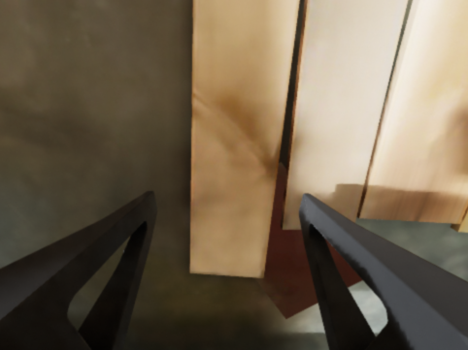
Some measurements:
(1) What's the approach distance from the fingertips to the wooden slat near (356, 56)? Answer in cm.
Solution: about 4.7 centimeters
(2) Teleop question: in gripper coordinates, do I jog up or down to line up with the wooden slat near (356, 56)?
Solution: up
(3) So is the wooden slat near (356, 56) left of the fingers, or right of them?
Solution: right
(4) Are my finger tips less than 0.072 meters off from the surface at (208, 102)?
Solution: yes
